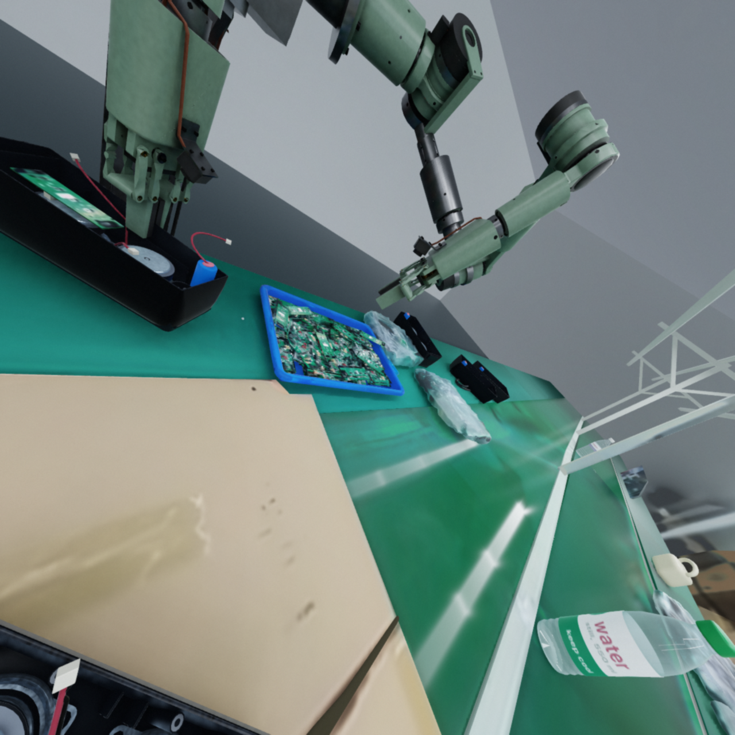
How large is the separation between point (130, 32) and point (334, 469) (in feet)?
1.516

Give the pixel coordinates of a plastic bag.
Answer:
(442,399)

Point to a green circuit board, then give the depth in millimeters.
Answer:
(85,210), 264 millimeters

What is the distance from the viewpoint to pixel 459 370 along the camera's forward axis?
3.381 ft

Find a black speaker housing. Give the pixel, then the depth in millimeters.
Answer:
(413,325), 987 millimeters

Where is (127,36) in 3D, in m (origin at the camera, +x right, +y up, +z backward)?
(-0.186, 0.257, -0.187)

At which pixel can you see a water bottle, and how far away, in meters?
[671, 638], 0.323 meters

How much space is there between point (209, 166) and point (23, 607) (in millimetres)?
398

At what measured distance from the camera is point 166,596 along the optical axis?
0.606 ft

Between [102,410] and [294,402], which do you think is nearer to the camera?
[102,410]

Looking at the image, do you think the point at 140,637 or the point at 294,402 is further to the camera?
the point at 294,402

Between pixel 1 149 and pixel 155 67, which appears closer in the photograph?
pixel 155 67

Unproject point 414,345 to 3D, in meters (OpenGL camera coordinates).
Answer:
(0.167, 0.076, -0.851)

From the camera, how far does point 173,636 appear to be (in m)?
0.175

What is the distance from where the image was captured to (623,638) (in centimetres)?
34.8

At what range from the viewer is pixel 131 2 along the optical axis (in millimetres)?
177

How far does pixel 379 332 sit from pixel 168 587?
2.089 feet

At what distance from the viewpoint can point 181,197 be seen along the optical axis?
314 mm

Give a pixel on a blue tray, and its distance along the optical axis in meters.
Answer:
(304, 379), 0.409 meters

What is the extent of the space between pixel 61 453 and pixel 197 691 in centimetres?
20.5

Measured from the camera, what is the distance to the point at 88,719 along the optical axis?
13.3 centimetres

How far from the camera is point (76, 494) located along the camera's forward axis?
0.188 meters
